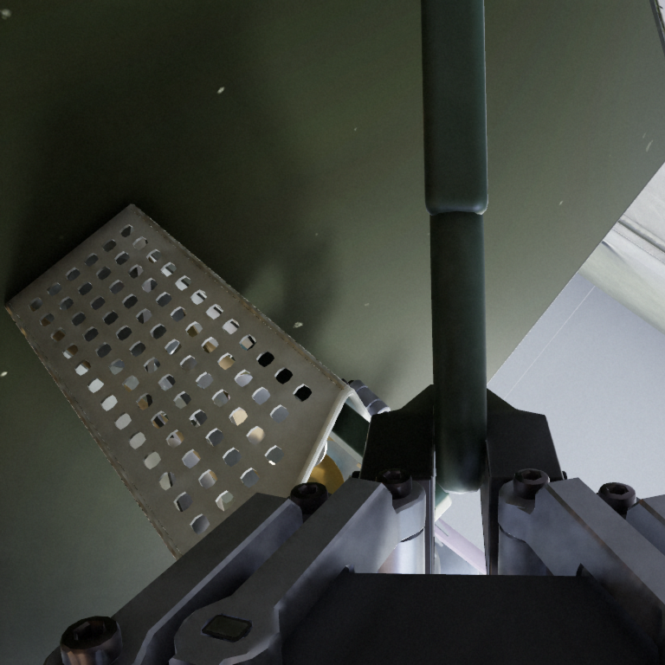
(1) Determine the lateral and vertical displacement of the end effector required to align it with the perforated utensil holder at column 307, row 429 in the gripper's frame. Use centimeters. Positive means right and up.
Solution: -4.6, -3.6
